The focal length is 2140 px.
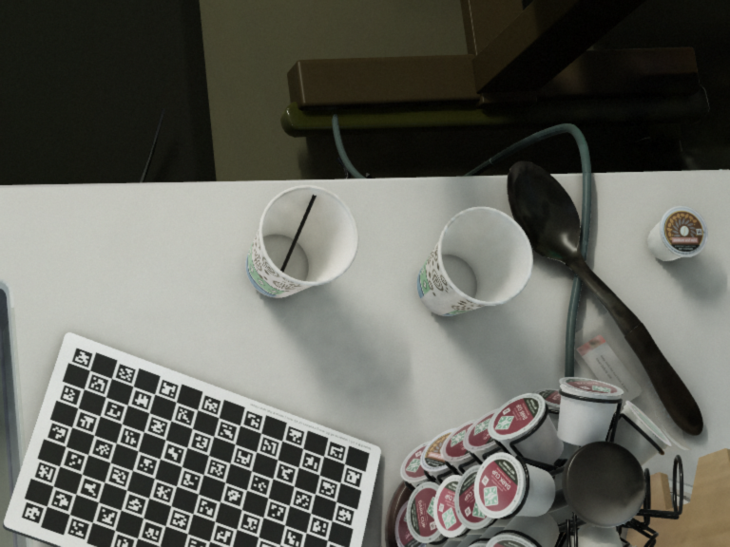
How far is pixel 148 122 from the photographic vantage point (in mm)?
2848

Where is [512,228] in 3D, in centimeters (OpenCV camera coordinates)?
(13.1, -4.0, 189.7)

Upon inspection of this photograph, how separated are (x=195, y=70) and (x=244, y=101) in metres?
0.079

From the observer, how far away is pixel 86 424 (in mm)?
1822

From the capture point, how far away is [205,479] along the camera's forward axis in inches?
72.34

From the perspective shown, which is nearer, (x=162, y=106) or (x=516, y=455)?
(x=516, y=455)

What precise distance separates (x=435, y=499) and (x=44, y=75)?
1267 mm

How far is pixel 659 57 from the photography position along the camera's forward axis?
2969 mm

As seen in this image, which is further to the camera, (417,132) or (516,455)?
(417,132)

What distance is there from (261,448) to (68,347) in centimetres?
19.0

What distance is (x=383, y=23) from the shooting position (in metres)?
3.000

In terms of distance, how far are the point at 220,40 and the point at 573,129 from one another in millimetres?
934

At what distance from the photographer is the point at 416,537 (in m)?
1.777

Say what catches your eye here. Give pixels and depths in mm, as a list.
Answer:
- black spoon (544,211): 2024 mm
- paper cup (495,251): 1939 mm
- coffee pod carousel (594,491): 1606 mm

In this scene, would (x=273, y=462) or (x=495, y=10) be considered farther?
(x=495, y=10)

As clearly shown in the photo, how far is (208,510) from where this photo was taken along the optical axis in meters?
1.823

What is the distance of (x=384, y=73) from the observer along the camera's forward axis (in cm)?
284.3

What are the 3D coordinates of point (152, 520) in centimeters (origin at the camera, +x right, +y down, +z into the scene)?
(-17.8, 20.8, 179.8)
